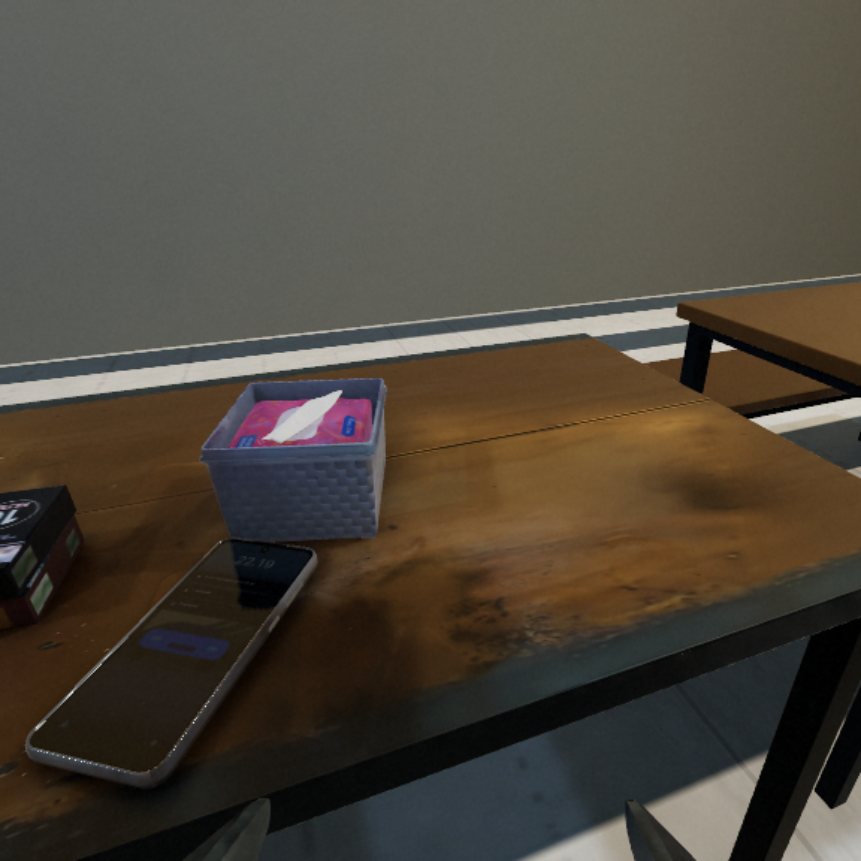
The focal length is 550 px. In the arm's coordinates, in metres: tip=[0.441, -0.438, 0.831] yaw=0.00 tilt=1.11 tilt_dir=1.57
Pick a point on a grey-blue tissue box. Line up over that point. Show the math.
Grey-blue tissue box: pixel (346, 497)
Spot straight below the gripper: below the picture
Offset right in the picture ~ -0.091 m
Offset up in the picture ~ 0.266 m
Picture right, in the arm's axes = (cos(yaw), sin(yaw)) = (cos(0.00), sin(0.00)) = (1.000, 0.000)
Picture up, in the arm's axes = (-sin(yaw), cos(yaw)) = (0.000, 1.000)
Move = offset right * picture right + offset up * picture up = -0.091 * (1.000, 0.000) + 0.266 * (0.000, 1.000) = (-0.091, 0.266) m
Goal = tip + move = (0.441, -0.438) + (-0.091, 0.266) = (0.350, -0.172) m
Length of the move = sqrt((-0.091)**2 + 0.266**2) = 0.281 m
Lined up already (within 0.02 m)? 0.281 >= 0.02, so no
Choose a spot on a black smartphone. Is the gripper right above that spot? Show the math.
Black smartphone: pixel (142, 686)
Spot straight below the gripper: below the picture
Offset right in the picture ~ -0.178 m
Offset up in the picture ~ 0.123 m
Picture right, in the arm's axes = (cos(yaw), sin(yaw)) = (cos(0.00), sin(0.00)) = (1.000, 0.000)
Picture up, in the arm's axes = (-sin(yaw), cos(yaw)) = (0.000, 1.000)
Move = offset right * picture right + offset up * picture up = -0.178 * (1.000, 0.000) + 0.123 * (0.000, 1.000) = (-0.178, 0.123) m
Goal = tip + move = (0.441, -0.438) + (-0.178, 0.123) = (0.263, -0.315) m
Length of the move = sqrt((-0.178)**2 + 0.123**2) = 0.216 m
Lined up (within 0.02 m)? 0.216 >= 0.02, so no
